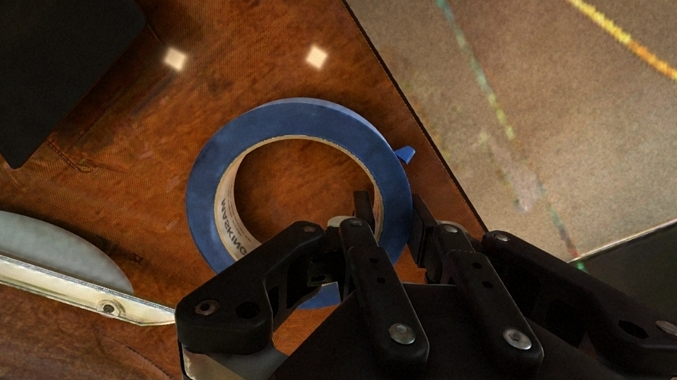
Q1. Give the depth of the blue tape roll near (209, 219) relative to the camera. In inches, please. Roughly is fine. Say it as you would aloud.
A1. Six inches.

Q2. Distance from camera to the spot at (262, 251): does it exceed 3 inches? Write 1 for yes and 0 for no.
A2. 1

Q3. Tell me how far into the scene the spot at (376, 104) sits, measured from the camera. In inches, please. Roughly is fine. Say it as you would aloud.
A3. Seven inches.

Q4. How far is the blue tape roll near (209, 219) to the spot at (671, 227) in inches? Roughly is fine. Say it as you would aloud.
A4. Fifty-eight inches.

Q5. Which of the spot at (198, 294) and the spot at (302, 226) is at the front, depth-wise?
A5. The spot at (198, 294).

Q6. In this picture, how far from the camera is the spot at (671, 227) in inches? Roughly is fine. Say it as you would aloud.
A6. Forty-two inches.

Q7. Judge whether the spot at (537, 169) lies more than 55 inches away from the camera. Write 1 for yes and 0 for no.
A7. 0

